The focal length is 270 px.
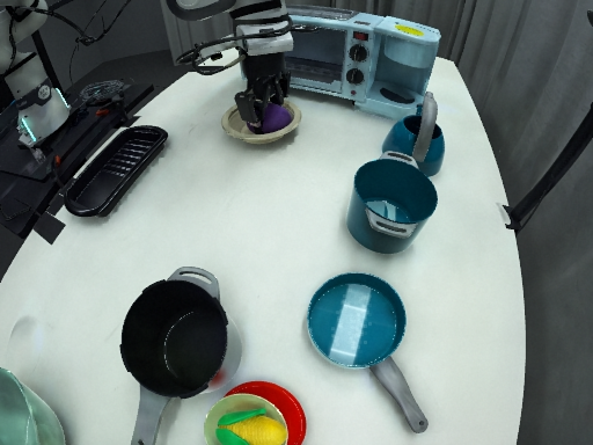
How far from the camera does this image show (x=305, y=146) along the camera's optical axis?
19.67 inches

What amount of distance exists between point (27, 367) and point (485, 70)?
185.9cm

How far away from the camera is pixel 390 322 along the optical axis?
304mm

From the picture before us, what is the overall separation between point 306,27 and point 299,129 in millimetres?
217

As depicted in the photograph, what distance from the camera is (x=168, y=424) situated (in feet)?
0.747

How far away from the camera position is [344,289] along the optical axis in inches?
13.09

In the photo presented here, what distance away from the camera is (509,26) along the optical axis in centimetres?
70.1

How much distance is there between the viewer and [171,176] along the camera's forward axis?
456 millimetres

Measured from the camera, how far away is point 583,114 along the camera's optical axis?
34.6 centimetres

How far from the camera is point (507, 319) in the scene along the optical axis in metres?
0.294

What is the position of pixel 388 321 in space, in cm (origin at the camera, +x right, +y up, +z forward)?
(11.2, -12.1, 30.5)

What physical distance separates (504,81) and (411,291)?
1.095m

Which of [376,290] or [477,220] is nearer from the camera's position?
[376,290]

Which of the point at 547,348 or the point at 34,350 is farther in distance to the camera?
the point at 547,348

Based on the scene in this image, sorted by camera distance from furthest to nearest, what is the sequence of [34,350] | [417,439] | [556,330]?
[556,330] → [34,350] → [417,439]

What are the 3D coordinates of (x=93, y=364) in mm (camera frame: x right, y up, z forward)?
(-272, -190, 258)

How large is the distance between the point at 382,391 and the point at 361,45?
0.573 m
